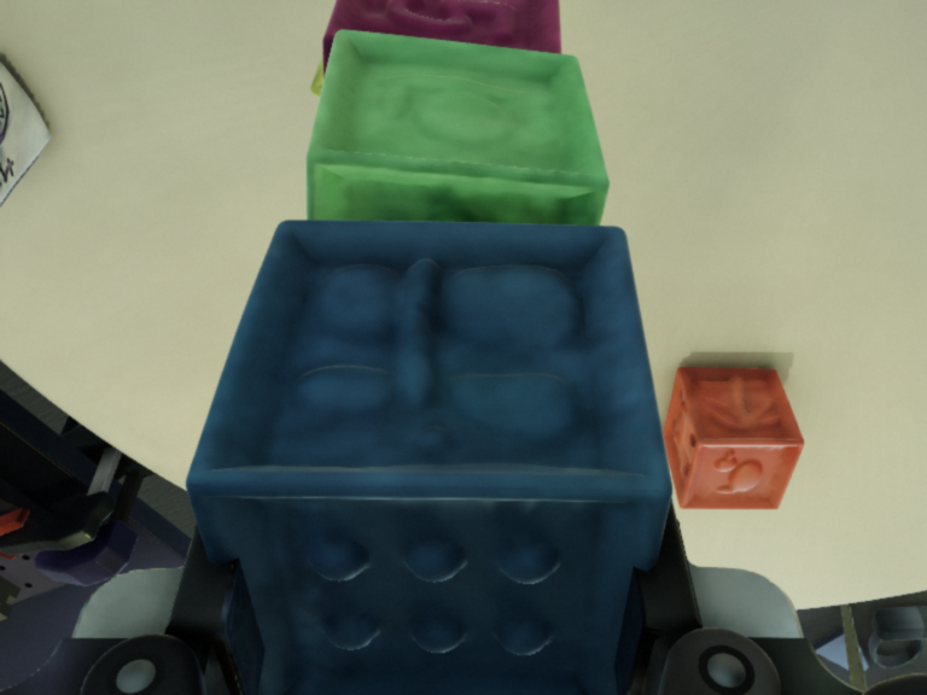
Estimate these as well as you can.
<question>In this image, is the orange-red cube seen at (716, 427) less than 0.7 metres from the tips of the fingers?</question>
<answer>yes</answer>
